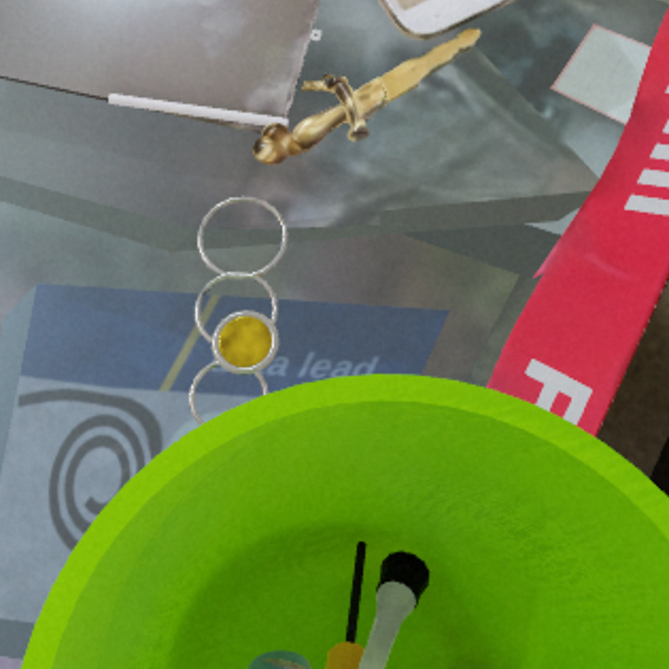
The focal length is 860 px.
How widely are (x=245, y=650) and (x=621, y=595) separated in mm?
119

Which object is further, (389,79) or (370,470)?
(389,79)

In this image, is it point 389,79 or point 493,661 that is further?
point 389,79

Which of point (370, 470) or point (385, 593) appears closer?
point (370, 470)

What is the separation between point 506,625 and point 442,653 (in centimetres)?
3.3

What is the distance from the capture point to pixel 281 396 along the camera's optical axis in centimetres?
14.4

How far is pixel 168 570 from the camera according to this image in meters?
0.184

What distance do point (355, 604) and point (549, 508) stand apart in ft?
0.289

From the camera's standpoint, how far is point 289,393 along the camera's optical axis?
14.5 centimetres

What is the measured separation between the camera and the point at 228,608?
246mm

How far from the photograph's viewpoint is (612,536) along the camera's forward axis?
157mm

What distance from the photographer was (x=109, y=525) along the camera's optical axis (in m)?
0.136

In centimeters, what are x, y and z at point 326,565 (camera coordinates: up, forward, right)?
(-6.8, 25.2, -0.3)

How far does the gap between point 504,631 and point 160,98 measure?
20.4cm

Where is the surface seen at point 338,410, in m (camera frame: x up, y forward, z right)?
(-0.013, 0.149, 0.001)

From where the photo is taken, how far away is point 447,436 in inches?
6.32

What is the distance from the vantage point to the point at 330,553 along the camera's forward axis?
0.832 ft
